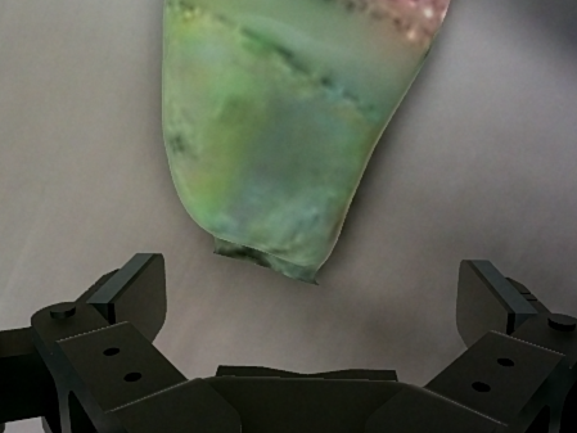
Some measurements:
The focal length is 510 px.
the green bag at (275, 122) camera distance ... 18.3 centimeters
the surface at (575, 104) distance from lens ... 19.7 centimeters
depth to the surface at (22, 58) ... 20.0 centimeters
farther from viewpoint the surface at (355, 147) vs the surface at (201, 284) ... the surface at (201, 284)
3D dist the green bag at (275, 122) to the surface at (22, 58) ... 10.5 centimeters
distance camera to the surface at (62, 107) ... 20.4 centimeters
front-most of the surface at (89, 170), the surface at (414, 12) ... the surface at (414, 12)
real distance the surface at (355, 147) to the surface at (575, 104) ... 9.0 centimeters
